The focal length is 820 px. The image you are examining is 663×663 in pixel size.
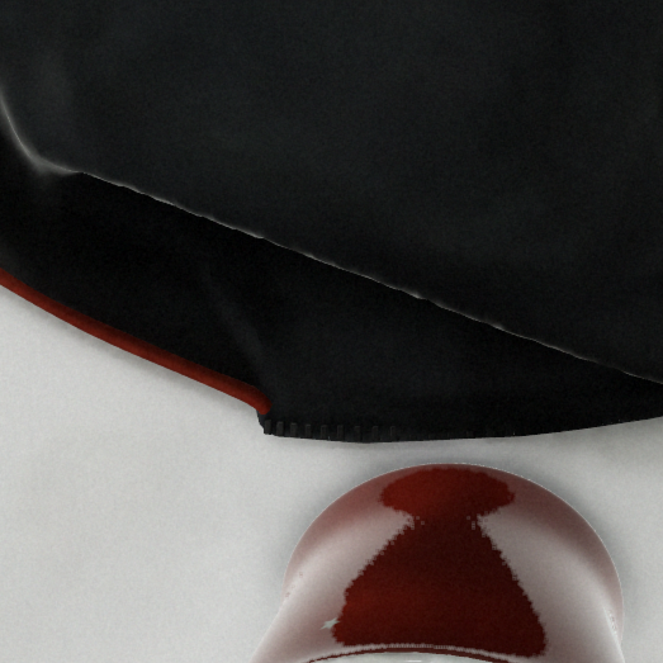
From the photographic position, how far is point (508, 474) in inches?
7.66

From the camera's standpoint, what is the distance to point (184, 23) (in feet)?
0.46

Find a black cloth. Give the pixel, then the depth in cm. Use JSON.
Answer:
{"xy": [486, 64], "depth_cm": 13.7}

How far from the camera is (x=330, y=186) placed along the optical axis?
0.476 feet

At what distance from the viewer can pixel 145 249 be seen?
0.19m

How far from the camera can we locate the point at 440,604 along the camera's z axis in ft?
0.44

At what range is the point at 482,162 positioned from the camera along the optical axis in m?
0.14

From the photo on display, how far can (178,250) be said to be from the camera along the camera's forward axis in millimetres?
191

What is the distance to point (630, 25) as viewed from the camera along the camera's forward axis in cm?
12.2
